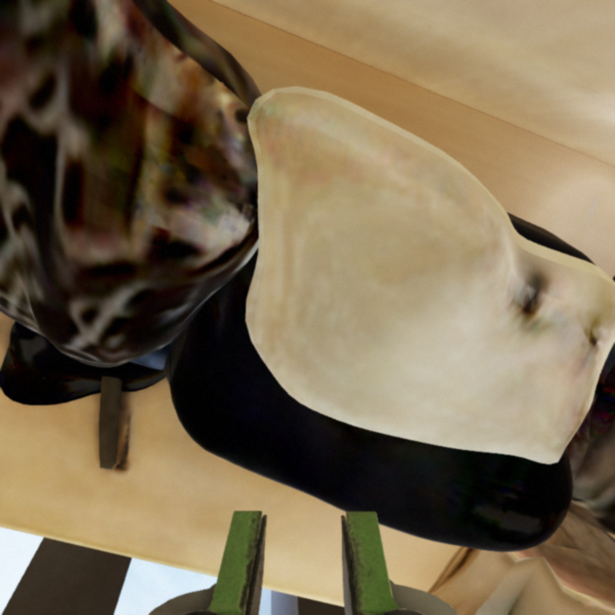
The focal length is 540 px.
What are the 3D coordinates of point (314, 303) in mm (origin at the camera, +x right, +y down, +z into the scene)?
(4, -2, 290)

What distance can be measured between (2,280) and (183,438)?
24.3cm

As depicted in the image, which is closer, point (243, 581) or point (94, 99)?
point (243, 581)

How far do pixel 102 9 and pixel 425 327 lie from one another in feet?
0.762

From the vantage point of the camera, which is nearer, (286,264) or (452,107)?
(286,264)

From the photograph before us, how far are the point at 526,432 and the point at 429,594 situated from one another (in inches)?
9.05

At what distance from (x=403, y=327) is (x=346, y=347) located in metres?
0.033

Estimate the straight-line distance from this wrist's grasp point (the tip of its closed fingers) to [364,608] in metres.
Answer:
0.040

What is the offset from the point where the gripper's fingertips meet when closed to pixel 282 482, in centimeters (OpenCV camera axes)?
(-1.8, 7.1, 27.6)

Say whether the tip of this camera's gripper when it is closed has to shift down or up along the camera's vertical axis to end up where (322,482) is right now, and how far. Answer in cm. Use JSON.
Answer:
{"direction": "down", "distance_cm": 6.5}

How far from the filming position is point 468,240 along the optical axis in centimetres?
26.6

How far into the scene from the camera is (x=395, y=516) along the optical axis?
394mm

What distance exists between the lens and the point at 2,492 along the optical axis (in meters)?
0.536

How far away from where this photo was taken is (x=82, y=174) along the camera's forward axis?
28.6 centimetres

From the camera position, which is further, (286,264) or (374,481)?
(374,481)

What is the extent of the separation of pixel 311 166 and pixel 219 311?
0.130 m

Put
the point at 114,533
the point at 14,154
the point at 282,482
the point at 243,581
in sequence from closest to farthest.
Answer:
the point at 243,581 < the point at 14,154 < the point at 282,482 < the point at 114,533

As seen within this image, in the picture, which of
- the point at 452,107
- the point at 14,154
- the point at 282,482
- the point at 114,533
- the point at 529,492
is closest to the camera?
the point at 14,154

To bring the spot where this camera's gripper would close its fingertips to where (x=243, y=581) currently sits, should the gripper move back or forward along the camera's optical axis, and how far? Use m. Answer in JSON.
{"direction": "back", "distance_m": 0.029}

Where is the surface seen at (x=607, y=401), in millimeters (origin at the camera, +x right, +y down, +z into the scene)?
(226, 71, 410)

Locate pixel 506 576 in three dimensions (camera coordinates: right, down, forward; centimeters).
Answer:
(17.3, 23.4, 47.5)

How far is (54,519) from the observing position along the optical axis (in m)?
0.550

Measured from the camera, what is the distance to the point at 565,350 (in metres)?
0.311

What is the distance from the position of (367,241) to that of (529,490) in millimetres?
227

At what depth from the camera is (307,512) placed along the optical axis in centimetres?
56.6

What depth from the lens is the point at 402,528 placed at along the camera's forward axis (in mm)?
399

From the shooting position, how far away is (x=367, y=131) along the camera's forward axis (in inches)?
10.31
